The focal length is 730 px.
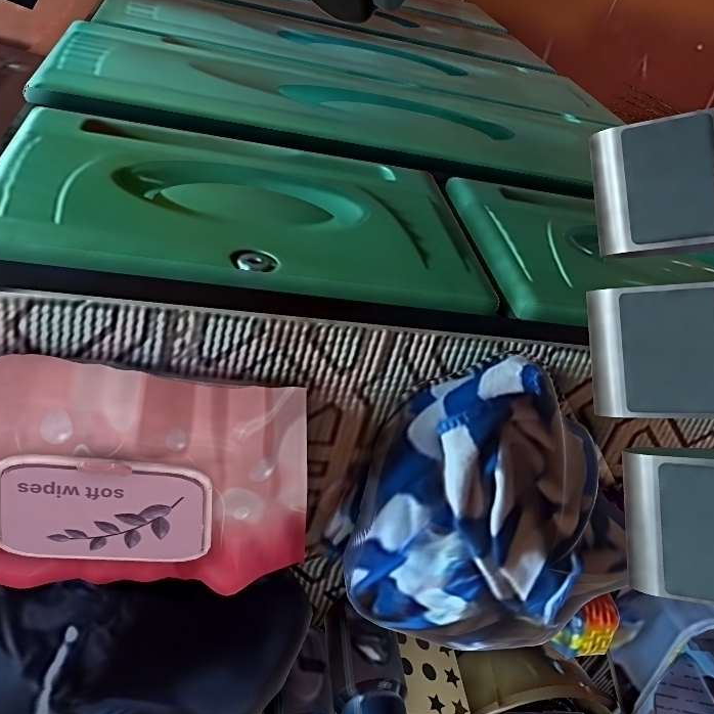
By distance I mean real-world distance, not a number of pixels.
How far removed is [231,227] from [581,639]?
1.098ft

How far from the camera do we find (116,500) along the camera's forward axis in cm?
34.6

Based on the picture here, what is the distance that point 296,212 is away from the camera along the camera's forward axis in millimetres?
435

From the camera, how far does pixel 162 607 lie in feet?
1.309

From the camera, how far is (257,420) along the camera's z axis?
347 mm

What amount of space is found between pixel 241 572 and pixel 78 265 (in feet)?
0.567

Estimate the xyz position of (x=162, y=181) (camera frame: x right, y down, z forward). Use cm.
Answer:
(-12.3, -11.2, 45.3)

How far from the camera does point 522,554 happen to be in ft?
1.238

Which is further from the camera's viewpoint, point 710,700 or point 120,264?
point 710,700

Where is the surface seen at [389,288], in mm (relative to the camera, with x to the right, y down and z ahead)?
(18, -38, 395)

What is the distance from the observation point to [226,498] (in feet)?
1.180

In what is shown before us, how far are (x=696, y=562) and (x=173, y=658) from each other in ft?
1.065

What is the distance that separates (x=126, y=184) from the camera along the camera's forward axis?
43.3 cm

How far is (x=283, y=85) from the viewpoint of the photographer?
0.626 m

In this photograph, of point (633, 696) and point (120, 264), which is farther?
point (633, 696)

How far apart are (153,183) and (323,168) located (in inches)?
4.59

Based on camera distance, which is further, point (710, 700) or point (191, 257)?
point (710, 700)
